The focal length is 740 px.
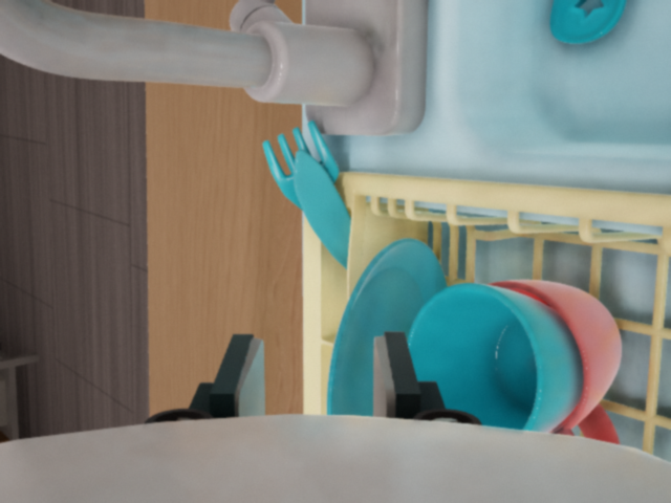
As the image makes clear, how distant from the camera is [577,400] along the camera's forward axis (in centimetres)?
25.2

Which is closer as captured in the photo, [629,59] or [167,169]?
[629,59]

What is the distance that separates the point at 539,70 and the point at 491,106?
3.3 cm

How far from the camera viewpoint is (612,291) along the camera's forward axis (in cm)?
28.7

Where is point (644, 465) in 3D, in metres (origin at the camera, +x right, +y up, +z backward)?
(0.037, -0.026, -0.090)

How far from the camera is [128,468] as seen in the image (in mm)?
81

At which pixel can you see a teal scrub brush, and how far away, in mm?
(565,29), 280 mm

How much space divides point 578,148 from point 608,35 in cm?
5.2

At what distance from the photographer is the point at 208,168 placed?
55.6 centimetres

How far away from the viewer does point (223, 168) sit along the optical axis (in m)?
0.541

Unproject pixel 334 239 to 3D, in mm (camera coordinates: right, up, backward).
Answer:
(0, 5, -296)

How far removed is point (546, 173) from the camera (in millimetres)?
234

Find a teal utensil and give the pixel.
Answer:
[320,216]

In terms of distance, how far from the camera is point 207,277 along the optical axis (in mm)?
574

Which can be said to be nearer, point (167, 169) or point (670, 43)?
point (670, 43)

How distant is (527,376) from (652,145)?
94mm

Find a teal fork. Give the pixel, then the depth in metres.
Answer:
(273, 161), 0.286 metres

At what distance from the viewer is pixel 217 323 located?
1.871 ft

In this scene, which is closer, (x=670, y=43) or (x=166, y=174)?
(x=670, y=43)

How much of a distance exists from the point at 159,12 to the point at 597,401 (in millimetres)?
462
